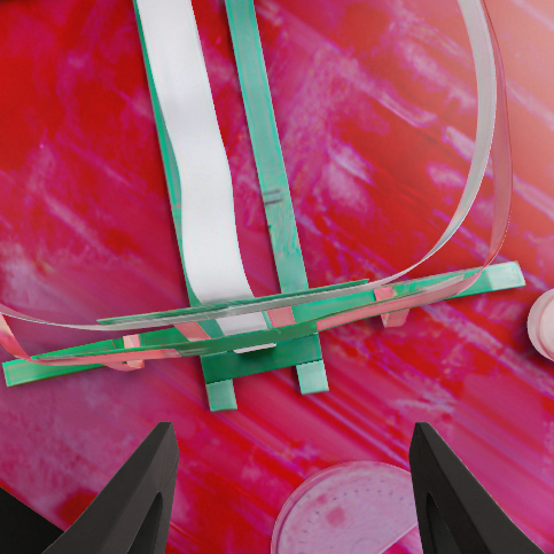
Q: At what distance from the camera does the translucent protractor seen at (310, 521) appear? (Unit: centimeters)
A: Looks like 25.3cm.
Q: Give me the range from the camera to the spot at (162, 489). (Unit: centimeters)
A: The spot at (162, 489) sits about 10.2cm away.
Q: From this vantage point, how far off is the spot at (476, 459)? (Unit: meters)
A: It's roughly 0.248m from the lens.
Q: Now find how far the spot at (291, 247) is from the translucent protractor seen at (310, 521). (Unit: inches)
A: roughly 6.1in
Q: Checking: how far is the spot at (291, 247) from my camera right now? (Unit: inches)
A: Depth: 9.6in.
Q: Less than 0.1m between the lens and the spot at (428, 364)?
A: No.
